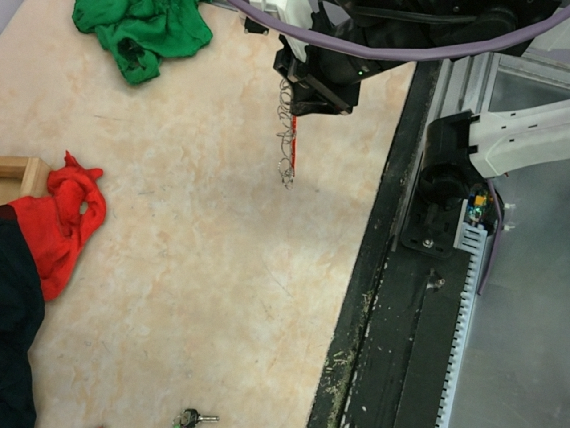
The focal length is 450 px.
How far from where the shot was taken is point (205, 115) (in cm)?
74.2

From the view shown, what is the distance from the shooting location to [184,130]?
2.405 ft

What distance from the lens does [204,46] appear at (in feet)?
2.575

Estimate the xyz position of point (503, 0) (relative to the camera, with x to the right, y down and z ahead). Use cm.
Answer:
(15.2, -14.9, 31.6)

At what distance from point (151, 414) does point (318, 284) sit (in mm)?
278

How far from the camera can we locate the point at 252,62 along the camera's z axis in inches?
30.60

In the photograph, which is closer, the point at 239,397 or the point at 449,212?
the point at 239,397

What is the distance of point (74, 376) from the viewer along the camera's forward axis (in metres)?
0.605

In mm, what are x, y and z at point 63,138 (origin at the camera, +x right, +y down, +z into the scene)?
(-359, -121, 732)

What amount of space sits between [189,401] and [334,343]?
20.6 centimetres

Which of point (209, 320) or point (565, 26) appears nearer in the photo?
point (565, 26)

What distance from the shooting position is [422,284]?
2.099ft

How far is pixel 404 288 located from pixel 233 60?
0.470 m

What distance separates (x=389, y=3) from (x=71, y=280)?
553 millimetres

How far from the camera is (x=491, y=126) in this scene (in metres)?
0.511

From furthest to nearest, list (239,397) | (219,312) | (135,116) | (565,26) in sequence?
(135,116) → (219,312) → (239,397) → (565,26)

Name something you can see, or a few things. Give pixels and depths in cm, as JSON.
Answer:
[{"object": "key", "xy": [198, 418], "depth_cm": 57.9}]

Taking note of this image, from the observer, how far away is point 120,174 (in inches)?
27.87
